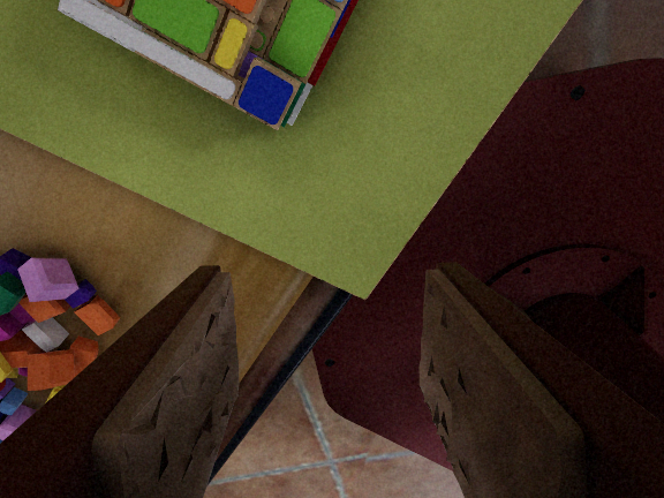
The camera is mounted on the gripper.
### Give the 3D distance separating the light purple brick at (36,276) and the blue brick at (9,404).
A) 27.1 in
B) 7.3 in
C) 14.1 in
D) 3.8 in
D) 3.8 in

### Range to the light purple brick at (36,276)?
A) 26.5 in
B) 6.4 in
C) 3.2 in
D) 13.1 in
B) 6.4 in

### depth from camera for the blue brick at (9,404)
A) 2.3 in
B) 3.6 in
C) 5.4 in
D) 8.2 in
D) 8.2 in

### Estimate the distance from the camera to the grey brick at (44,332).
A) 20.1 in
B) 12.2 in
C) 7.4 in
C) 7.4 in

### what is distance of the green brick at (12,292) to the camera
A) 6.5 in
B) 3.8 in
A) 6.5 in

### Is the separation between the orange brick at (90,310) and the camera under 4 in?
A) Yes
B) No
B) No

